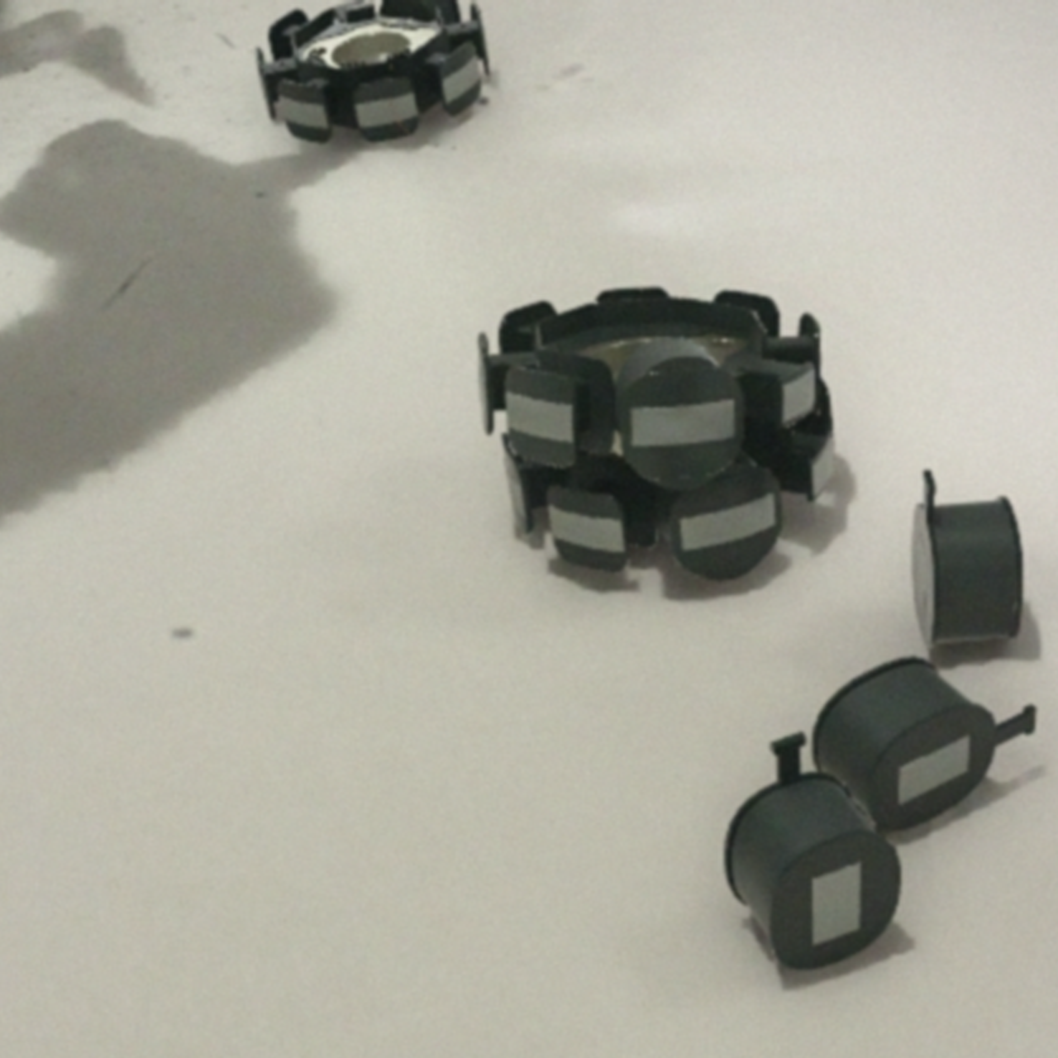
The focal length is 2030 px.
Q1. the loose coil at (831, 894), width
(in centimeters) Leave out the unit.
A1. 3.9

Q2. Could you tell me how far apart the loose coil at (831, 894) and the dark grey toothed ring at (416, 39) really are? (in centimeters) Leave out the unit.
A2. 46.1

